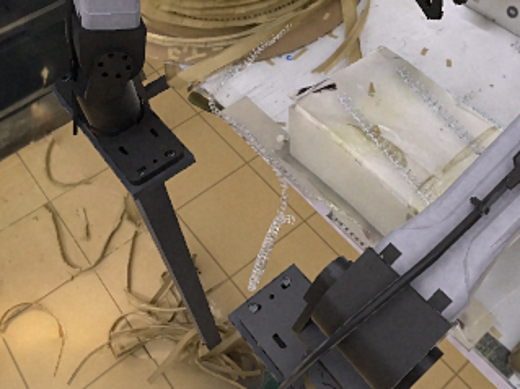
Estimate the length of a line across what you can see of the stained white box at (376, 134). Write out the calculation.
Physical size ≈ 18.0 cm
Opposite edges: (332, 189), (426, 74)
Apparent size = √((426 - 332)² + (189 - 74)²) = 149 px
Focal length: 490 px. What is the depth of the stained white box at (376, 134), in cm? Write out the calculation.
Distance = focal length · physical size / apparent size = 490 · 18.0 / 149 = 59.2 cm
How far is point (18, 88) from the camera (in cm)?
182.2
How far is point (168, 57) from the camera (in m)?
0.776
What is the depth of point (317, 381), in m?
0.350
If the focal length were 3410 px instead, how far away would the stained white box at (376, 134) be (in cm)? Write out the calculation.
Distance = focal length · physical size / apparent size = 3410 · 18.0 / 149 = 411.9 cm
